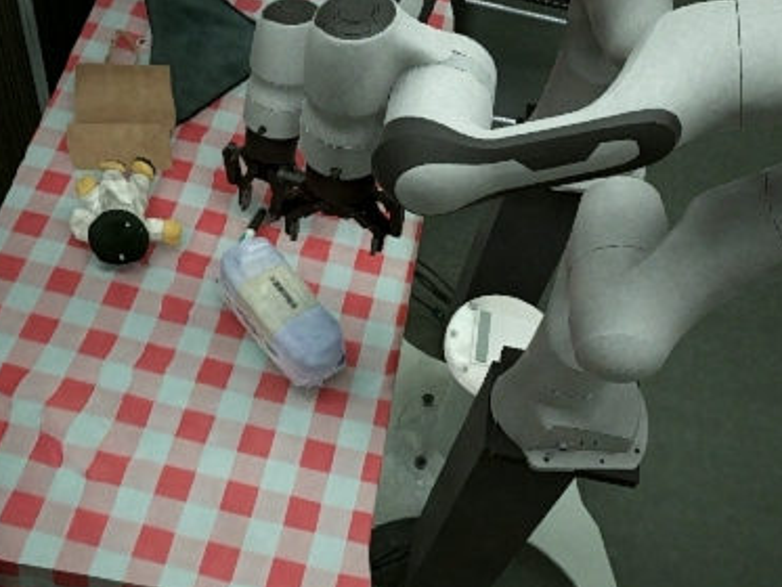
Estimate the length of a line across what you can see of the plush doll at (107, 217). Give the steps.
Actual span ~ 11.4 cm
Edges: (73, 234), (146, 200)
Span in pixels = sqrt((146 - 73)**2 + (234 - 200)**2) = 81 px
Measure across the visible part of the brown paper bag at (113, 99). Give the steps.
Actual span ~ 15.2 cm
Edges: (75, 99), (173, 99)
Span in pixels = 173 - 75 = 98 px
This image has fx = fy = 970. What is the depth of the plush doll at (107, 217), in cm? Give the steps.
Distance = focal length * actual span / span in pixels = 970 * 11.4 / 81 = 136.5 cm
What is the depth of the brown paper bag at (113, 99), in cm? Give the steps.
Distance = focal length * actual span / span in pixels = 970 * 15.2 / 98 = 150.4 cm
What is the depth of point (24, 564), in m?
1.14
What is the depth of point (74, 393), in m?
1.27
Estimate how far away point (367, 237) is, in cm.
149.3
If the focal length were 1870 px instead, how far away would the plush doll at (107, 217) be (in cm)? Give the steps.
Distance = focal length * actual span / span in pixels = 1870 * 11.4 / 81 = 263.2 cm
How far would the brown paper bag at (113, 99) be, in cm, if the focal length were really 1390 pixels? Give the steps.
Distance = focal length * actual span / span in pixels = 1390 * 15.2 / 98 = 215.6 cm
